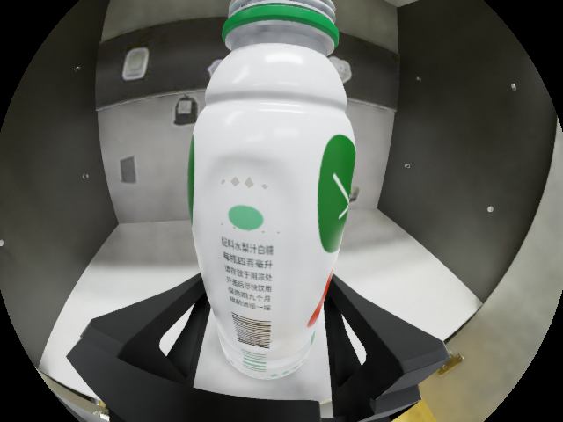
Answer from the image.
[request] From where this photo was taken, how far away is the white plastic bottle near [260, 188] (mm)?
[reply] 47
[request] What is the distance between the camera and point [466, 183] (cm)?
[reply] 19.0
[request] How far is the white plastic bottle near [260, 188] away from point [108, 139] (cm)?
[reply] 34.1
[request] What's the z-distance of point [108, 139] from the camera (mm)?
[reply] 223
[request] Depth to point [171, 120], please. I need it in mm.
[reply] 243
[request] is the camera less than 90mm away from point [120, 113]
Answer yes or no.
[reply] No
